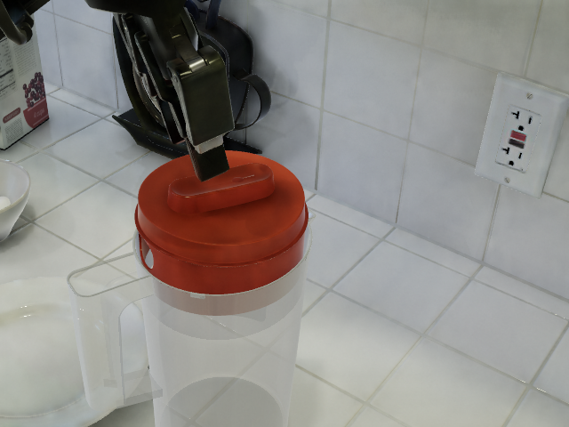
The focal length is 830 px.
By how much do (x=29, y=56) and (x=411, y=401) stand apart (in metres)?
0.66

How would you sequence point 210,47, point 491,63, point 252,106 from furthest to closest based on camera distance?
point 252,106
point 491,63
point 210,47

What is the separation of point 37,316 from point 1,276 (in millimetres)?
90

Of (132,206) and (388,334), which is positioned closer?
(388,334)

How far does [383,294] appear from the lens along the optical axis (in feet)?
2.86

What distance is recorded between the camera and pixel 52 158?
41.81 inches

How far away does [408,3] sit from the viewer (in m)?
0.83

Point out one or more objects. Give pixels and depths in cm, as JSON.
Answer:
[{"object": "clear plastic container", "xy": [233, 354], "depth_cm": 59.0}]

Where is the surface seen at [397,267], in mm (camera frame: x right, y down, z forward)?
(124, 59, 911)

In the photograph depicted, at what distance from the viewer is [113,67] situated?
113.4 cm

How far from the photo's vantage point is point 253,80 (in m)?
0.95

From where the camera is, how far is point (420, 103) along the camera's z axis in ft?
2.88

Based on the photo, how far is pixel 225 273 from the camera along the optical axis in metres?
0.55

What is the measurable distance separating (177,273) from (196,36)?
0.17 metres

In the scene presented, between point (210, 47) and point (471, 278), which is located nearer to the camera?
point (210, 47)

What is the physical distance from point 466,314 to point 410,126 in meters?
0.21

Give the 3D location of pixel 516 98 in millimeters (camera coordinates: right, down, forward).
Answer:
(224, -111, 799)

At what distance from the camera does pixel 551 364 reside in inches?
31.45
